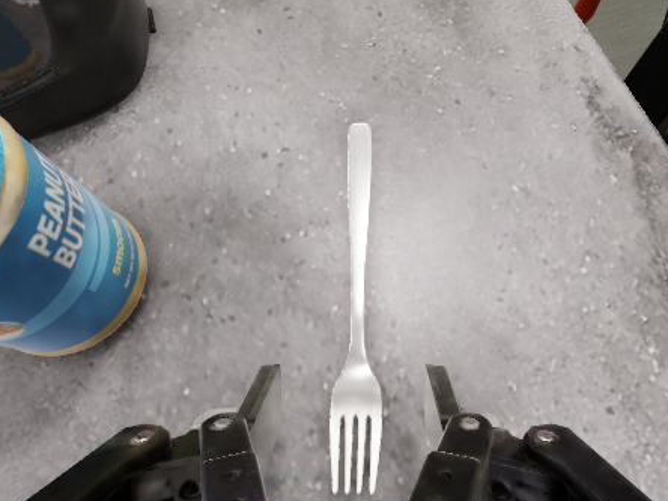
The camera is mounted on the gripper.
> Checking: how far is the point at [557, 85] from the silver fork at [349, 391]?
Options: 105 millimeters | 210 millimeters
210 millimeters
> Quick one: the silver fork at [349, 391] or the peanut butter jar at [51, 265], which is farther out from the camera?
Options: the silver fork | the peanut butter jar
the silver fork
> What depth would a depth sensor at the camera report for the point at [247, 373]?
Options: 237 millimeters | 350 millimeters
237 millimeters
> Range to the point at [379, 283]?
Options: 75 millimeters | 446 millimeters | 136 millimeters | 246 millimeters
246 millimeters
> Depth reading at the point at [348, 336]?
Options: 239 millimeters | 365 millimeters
239 millimeters
